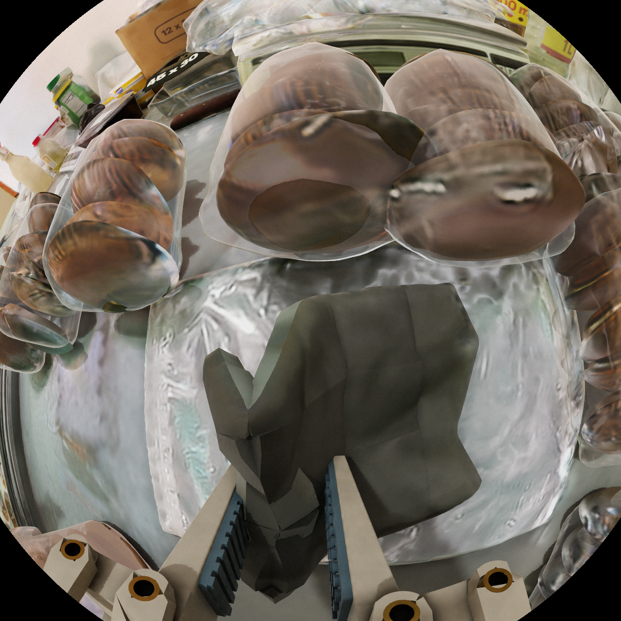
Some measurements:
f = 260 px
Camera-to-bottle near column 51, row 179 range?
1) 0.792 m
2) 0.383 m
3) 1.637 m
2)
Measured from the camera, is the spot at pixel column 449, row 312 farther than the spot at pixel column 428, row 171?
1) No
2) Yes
2)
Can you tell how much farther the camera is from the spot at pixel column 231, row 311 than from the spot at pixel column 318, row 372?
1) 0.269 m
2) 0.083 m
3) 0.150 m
2)
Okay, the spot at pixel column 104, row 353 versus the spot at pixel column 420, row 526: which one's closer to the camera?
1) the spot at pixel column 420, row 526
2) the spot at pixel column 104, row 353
1)
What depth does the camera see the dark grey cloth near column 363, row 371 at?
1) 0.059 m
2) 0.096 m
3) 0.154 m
2)
